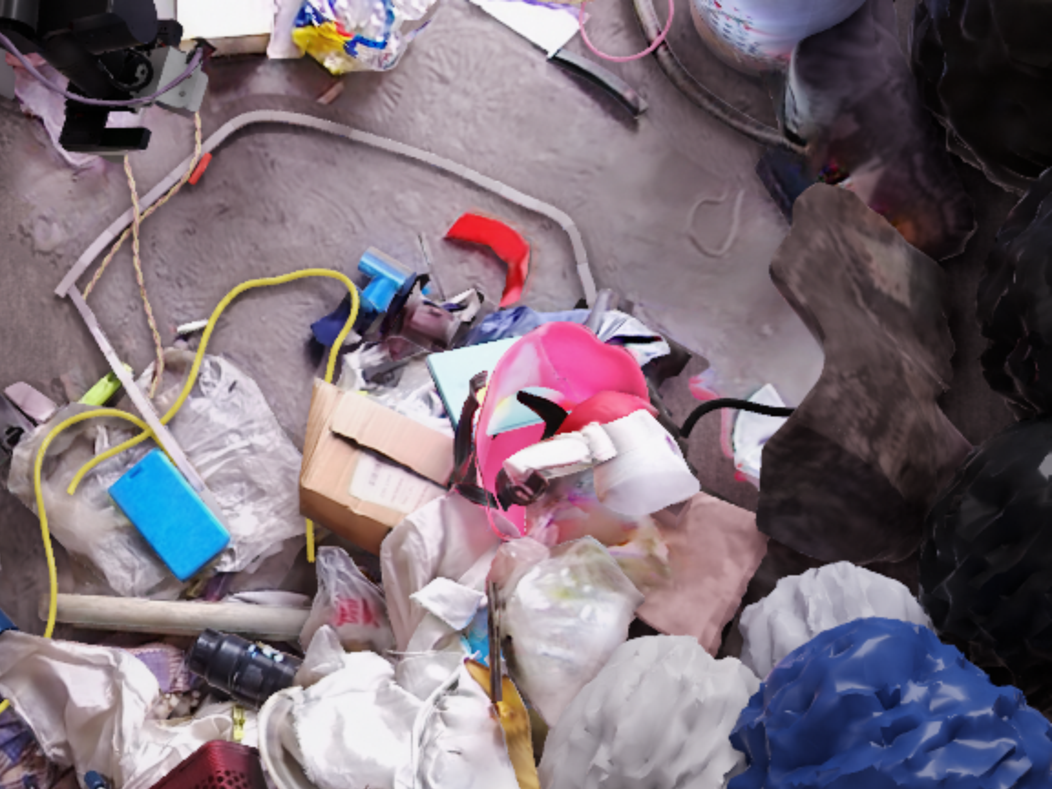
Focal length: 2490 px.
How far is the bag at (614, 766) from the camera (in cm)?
261.4
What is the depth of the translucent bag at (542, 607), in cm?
258.8
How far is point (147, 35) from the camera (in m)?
2.354
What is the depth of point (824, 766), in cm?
233.6
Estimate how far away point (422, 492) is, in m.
2.643
